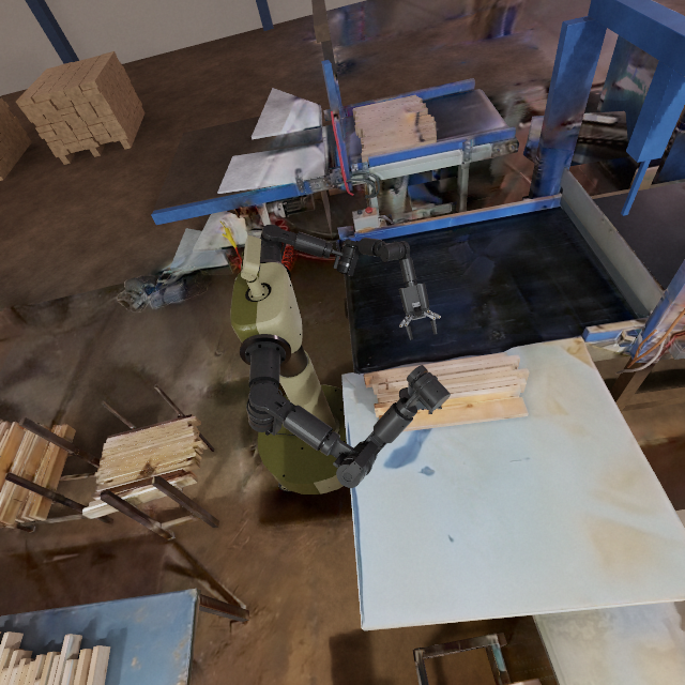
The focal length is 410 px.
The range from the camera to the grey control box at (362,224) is 2.12 m.
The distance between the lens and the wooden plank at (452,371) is 1.50 m.
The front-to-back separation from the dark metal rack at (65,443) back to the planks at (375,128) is 0.64 m.
